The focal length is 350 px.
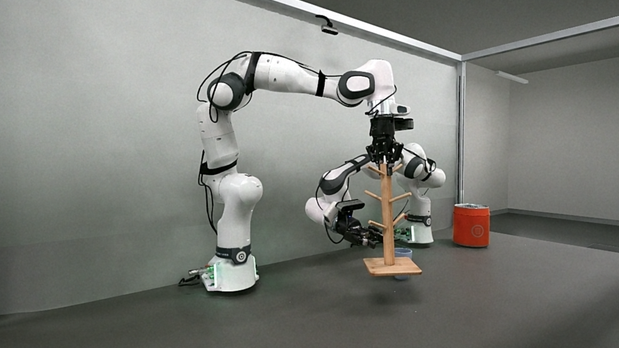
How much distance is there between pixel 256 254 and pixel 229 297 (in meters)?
0.356

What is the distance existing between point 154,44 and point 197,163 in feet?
1.474

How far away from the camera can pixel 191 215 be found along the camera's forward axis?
4.499ft

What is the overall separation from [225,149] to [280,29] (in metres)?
0.713

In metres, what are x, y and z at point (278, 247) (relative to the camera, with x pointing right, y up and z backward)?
(-0.135, -0.328, -1.604)

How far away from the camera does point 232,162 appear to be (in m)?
1.209

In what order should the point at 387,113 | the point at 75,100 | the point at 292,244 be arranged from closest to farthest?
the point at 387,113, the point at 75,100, the point at 292,244

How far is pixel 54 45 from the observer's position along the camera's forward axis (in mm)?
1109

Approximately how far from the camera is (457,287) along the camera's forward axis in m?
1.258

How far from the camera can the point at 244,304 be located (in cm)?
112.7

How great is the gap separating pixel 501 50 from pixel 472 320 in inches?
69.96

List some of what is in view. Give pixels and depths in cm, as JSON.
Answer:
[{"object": "large orange can", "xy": [464, 219], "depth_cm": 180.0}, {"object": "wooden mug rack", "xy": [387, 263], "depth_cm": 111.8}]

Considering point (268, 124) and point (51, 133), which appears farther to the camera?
point (268, 124)

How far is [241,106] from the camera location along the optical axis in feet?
3.727

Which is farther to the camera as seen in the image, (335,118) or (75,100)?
(335,118)

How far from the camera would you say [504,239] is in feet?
6.578

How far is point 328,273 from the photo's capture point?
141.9cm

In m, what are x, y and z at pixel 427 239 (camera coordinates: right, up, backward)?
(0.610, -0.339, -1.799)
